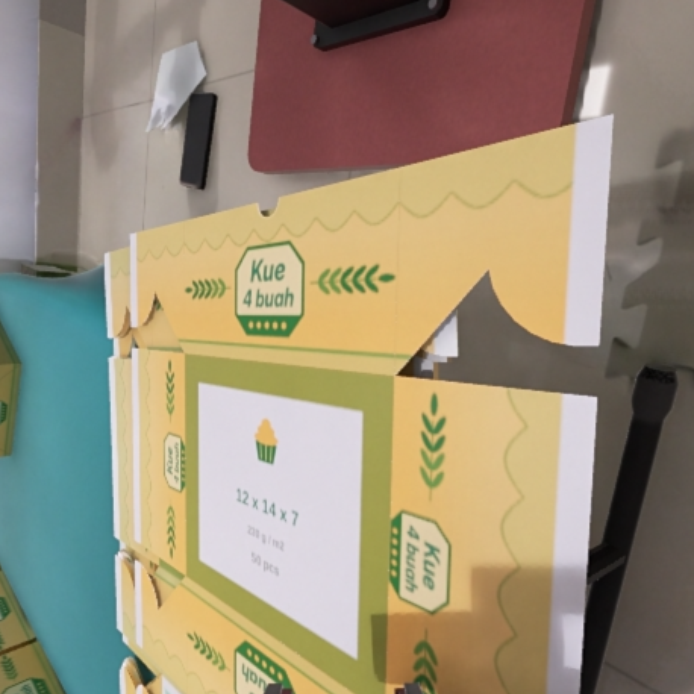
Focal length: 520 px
Report the depth value at pixel 126,509. Answer: Its depth is about 336 millimetres.
closer to camera: pixel 194,672 or pixel 96,146? Answer: Pixel 194,672, I think.
Please estimate how far pixel 96,253 lies from pixel 194,672. Answer: It's about 1220 millimetres.
Farther one, pixel 550,181 or pixel 96,253? Answer: Pixel 96,253 is the farther one.
Can you measure pixel 96,146 to pixel 550,181? Answer: I get 1382 millimetres.
Please compute the straight-line distance between pixel 126,509 and pixel 173,267. Answer: approx 167 millimetres
Estimate the camera's range to pixel 173,267. Answer: The depth is 279 millimetres.
Estimate depth: pixel 134,444. Answer: I'd say 319 millimetres.
